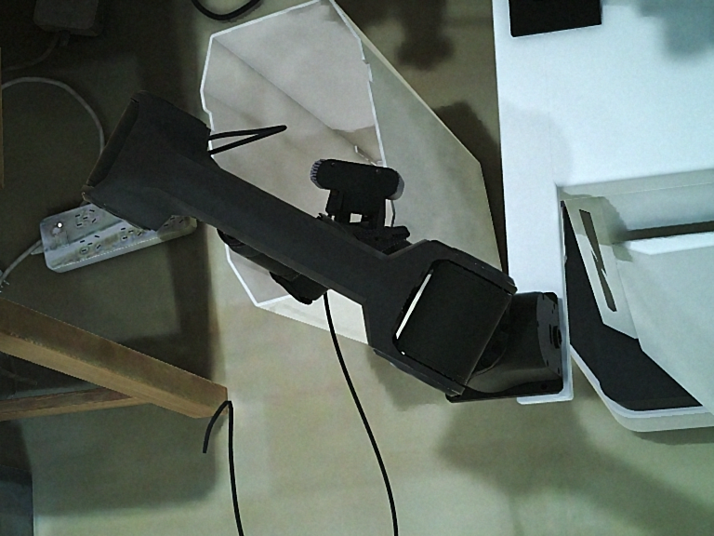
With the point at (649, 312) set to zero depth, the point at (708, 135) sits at -1.0ft.
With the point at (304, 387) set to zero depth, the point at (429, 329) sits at -3.3ft.
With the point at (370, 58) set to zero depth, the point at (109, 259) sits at 1.8ft.
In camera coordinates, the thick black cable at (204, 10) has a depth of 8.2ft.
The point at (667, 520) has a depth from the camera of 7.3ft.
